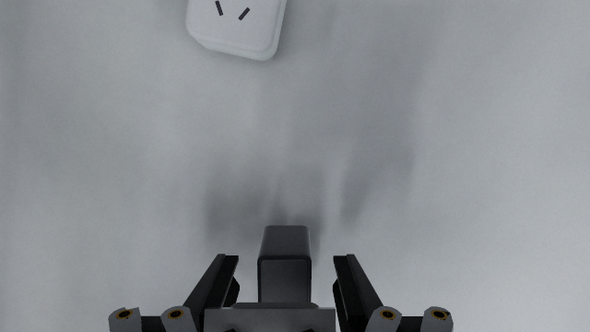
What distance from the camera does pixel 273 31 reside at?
7.38 inches

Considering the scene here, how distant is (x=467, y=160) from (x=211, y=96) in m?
0.181

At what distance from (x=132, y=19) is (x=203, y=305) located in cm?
18.2

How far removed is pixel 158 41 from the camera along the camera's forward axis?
0.714ft

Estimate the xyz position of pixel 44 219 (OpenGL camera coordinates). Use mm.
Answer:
(-178, -38, -238)

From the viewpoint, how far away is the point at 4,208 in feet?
0.776

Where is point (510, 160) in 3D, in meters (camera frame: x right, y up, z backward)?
(0.149, 0.004, -0.232)

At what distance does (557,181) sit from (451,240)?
8.3cm

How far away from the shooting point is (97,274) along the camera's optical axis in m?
0.245

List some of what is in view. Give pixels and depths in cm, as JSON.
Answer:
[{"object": "black power adapter", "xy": [282, 259], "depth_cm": 17.7}]

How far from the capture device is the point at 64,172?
0.762 feet

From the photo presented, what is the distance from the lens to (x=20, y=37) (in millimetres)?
217

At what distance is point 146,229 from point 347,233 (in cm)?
14.4

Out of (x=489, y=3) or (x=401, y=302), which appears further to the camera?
(x=401, y=302)

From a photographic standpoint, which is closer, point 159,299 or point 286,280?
point 286,280

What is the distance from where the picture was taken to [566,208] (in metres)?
0.238

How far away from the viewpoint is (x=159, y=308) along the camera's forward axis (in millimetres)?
250
